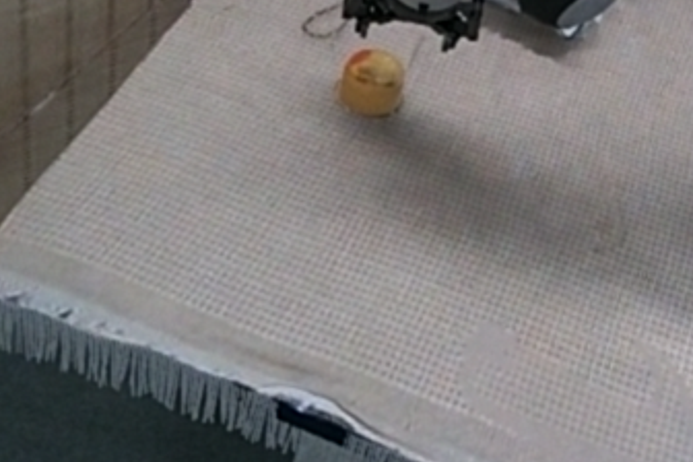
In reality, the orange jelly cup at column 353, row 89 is 0.3 feet wide.
